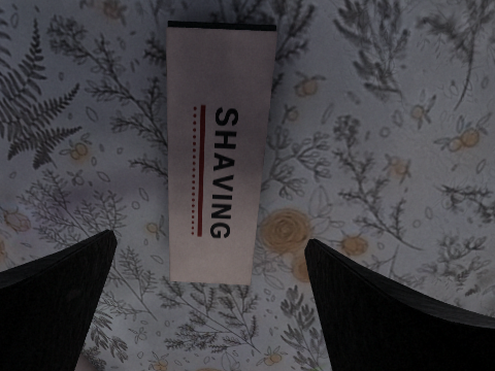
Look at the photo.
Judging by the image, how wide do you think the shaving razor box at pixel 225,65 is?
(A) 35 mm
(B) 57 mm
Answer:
B
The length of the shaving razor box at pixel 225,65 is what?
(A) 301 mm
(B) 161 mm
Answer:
B
